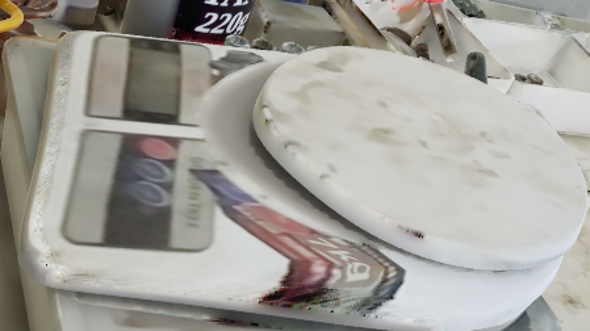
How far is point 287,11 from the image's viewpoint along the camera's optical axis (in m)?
0.690

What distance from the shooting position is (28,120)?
1.548ft

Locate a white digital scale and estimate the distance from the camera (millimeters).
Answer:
(340, 159), 442 millimeters

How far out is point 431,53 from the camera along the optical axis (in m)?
0.806

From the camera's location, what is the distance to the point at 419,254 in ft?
1.379

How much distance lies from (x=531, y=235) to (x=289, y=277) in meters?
0.107

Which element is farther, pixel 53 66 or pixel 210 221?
pixel 53 66

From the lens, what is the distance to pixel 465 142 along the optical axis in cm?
48.8

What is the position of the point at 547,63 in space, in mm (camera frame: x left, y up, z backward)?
(-205, 83, -854)

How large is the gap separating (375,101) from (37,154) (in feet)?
0.500

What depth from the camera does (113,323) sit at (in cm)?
39.0

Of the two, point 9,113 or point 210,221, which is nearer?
point 210,221

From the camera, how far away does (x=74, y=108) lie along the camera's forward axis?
1.504 ft

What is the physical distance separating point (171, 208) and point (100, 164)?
0.120 feet

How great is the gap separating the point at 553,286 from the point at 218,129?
24.3 centimetres

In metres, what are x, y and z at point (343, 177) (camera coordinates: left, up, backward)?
(-0.020, -0.005, -0.431)

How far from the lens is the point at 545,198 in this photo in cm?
46.8
